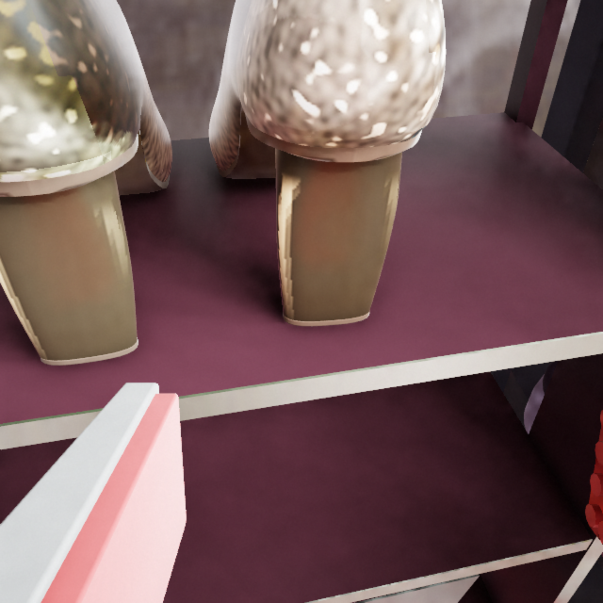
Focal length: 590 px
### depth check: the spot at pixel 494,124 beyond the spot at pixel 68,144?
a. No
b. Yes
b

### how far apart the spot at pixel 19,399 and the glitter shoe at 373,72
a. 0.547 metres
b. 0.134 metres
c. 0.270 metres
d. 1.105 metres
b

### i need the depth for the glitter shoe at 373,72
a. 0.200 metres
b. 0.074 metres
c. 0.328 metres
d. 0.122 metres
d

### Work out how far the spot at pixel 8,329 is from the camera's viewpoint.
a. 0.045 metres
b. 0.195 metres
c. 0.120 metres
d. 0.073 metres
b

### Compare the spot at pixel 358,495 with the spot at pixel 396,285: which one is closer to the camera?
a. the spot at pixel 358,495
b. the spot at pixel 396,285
b

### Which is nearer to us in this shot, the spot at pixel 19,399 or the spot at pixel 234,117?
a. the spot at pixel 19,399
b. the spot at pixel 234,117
a

